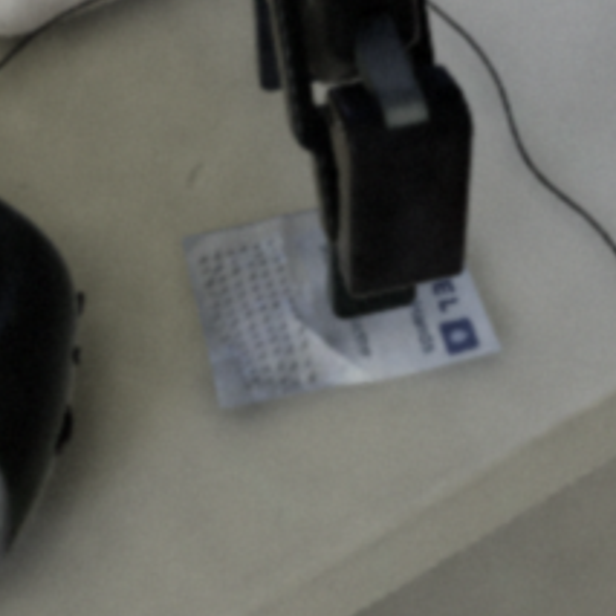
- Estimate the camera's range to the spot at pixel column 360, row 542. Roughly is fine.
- 53 cm from the camera.
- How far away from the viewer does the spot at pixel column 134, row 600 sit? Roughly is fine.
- 52 cm.
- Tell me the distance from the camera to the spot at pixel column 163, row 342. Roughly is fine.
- Roughly 57 cm from the viewpoint.
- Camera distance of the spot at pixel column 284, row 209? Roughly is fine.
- Around 59 cm.
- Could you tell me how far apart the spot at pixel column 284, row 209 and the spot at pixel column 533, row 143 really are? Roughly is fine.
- 7 cm or so.
